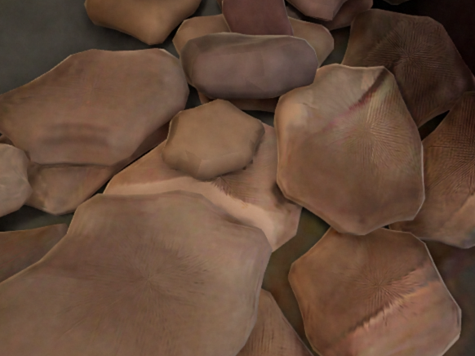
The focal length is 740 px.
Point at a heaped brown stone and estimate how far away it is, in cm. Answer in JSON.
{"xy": [139, 90], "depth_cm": 15.2}
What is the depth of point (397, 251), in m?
0.16
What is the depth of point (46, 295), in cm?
12.5
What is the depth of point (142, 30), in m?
0.19
